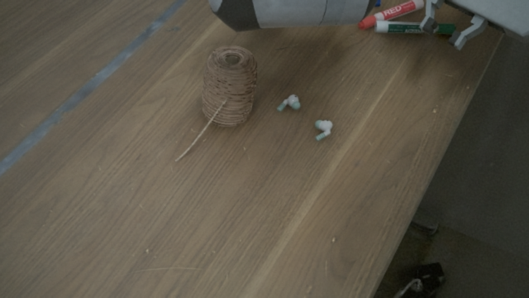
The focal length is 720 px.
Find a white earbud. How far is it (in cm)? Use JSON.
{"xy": [319, 125], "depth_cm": 94.5}
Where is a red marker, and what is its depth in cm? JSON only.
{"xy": [410, 6], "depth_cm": 114.3}
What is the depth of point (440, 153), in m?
0.930
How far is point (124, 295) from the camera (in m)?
0.760
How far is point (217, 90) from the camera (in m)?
0.912
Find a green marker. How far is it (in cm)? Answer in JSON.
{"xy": [395, 26], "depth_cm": 110.2}
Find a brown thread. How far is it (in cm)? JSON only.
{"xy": [233, 108], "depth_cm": 92.6}
